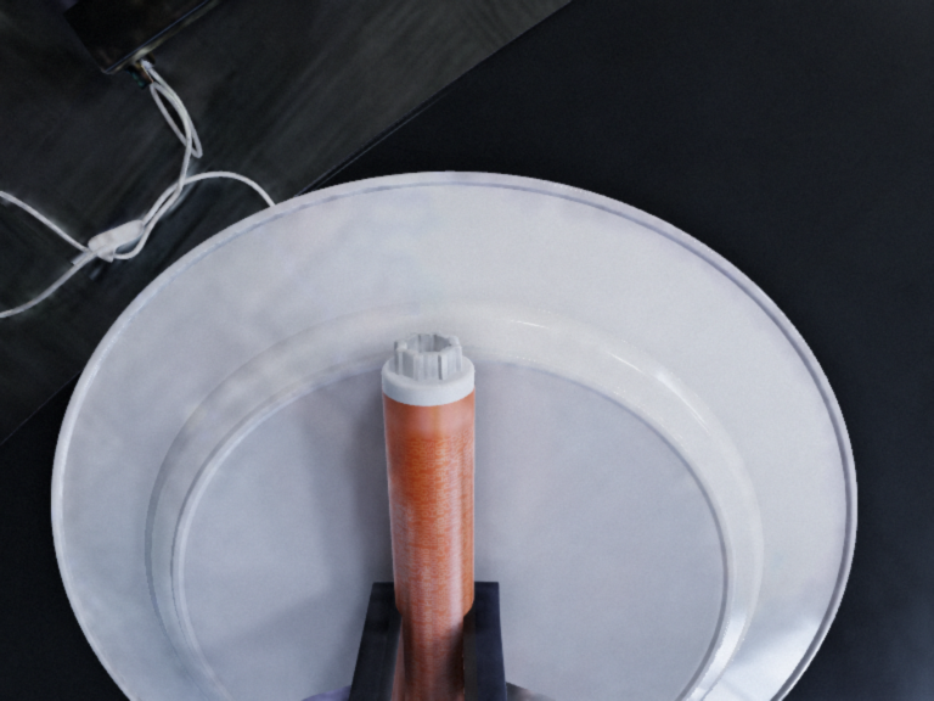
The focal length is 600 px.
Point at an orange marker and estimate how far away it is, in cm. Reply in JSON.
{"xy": [434, 369], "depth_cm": 9.8}
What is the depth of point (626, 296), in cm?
11.9
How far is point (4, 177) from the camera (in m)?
0.81
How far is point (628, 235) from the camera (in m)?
0.12
